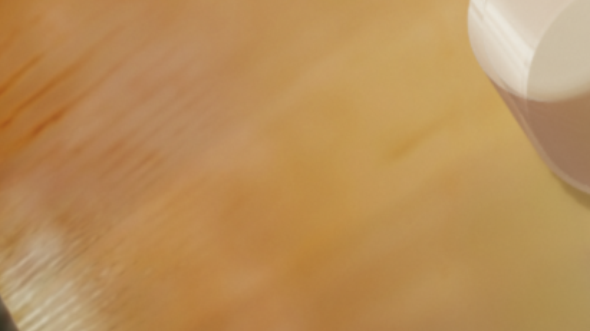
[INFO] the point at (94,39) z-depth: 123 centimetres.
[INFO] viewer distance to the point at (487,195): 113 centimetres.
[INFO] the point at (365,144) distance to camera: 116 centimetres.
[INFO] distance camera to the point at (150,111): 121 centimetres.
[INFO] the point at (102,255) depth (from camera): 120 centimetres.
[INFO] the point at (382,95) z distance from camera: 117 centimetres.
[INFO] the point at (226,75) z distance from camera: 120 centimetres.
